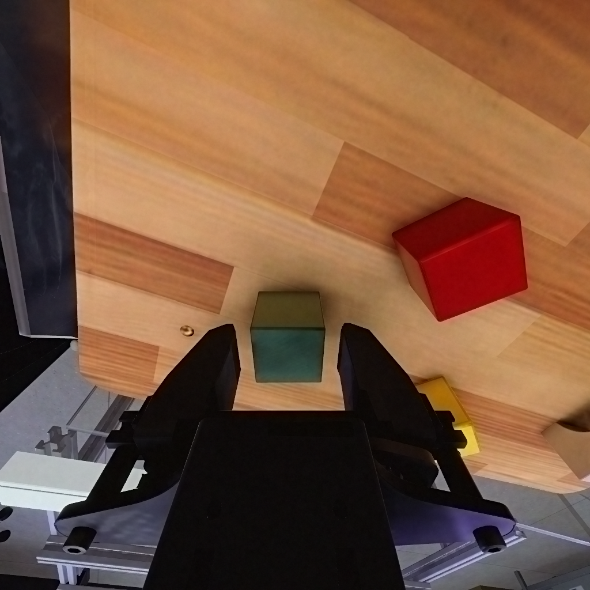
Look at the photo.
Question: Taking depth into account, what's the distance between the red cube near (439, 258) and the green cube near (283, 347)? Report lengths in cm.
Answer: 6.3 cm

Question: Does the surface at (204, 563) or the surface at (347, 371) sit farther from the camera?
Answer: the surface at (347, 371)

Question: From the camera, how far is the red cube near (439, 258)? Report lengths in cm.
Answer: 8.4 cm

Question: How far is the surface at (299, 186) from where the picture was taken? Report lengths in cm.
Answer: 10.0 cm

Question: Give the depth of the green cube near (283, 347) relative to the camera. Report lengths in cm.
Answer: 10.3 cm

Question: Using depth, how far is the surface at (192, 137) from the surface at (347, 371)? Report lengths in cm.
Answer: 9.9 cm

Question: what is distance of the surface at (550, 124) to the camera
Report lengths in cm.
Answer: 9.0 cm

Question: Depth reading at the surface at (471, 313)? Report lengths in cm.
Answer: 13.0 cm

